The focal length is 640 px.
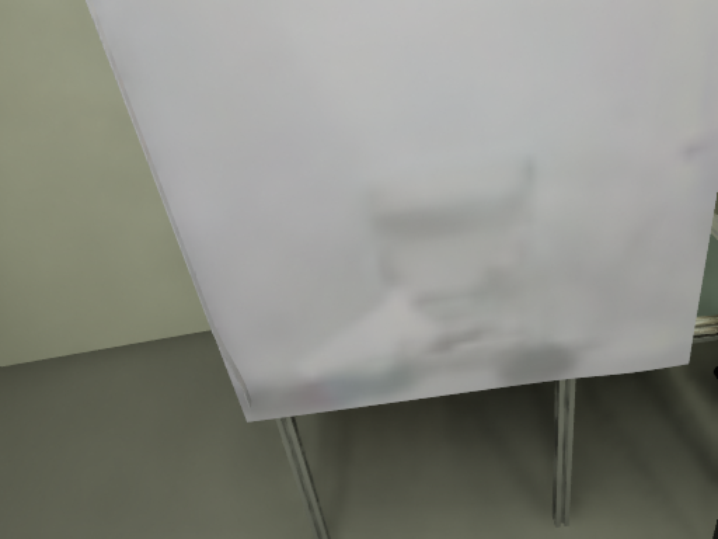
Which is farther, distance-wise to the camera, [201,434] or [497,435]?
[201,434]

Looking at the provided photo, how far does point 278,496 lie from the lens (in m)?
2.133

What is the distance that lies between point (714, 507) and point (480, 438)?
28.09 inches

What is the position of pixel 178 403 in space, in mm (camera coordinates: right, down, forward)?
(-728, 541, 2582)

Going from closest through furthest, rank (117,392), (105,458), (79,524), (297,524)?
(297,524)
(79,524)
(105,458)
(117,392)

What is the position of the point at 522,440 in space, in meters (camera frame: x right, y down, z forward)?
(0.554, 0.578, 2.169)

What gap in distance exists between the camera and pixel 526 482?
203.0 cm

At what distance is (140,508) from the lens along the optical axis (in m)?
2.177

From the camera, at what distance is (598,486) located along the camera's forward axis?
1.979m

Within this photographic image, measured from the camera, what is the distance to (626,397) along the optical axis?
2251 mm

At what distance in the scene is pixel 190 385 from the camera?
8.739 feet

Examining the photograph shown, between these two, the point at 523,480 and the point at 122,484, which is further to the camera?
the point at 122,484

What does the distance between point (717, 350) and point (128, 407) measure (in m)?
2.298

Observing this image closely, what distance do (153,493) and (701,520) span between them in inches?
68.67

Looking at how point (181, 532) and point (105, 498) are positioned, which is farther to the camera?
point (105, 498)

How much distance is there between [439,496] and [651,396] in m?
0.840

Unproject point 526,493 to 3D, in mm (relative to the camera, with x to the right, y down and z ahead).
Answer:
(524, 699, 1997)

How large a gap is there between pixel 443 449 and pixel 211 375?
1060mm

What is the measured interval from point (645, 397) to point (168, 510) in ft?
5.529

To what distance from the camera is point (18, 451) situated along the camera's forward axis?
8.192ft

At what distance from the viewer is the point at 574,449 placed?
82.83 inches

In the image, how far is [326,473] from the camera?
217.9 centimetres

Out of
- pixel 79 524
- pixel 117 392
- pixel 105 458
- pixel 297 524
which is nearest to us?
pixel 297 524
